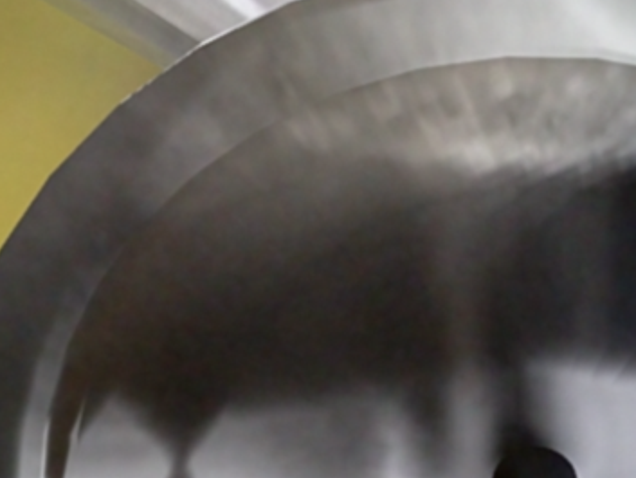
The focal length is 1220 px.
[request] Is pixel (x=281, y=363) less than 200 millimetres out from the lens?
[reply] Yes
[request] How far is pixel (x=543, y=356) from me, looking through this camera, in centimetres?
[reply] About 8.2 centimetres from the camera.
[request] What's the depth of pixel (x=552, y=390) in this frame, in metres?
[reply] 0.083 metres.
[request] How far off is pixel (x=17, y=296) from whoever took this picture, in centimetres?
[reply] 7.7 centimetres or so.
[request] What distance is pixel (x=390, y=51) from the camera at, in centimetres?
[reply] Approximately 6.8 centimetres.
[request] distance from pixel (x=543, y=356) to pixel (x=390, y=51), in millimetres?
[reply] Around 25 millimetres.
